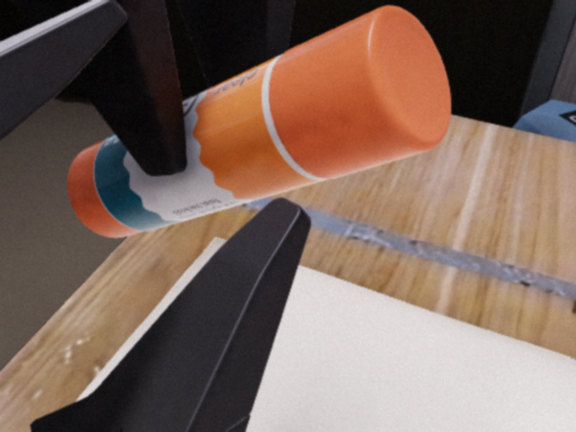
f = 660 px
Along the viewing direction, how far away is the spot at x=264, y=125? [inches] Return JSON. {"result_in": 5.2}
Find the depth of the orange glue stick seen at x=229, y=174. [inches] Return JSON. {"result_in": 5.7}
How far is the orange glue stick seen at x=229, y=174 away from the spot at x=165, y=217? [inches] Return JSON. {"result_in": 1.2}
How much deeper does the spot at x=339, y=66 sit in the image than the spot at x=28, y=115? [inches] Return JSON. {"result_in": 1.2}
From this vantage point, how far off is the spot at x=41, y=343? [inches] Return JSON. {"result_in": 15.2}
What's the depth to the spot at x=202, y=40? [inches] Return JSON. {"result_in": 7.0}
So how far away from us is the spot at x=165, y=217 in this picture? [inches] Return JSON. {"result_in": 6.6}
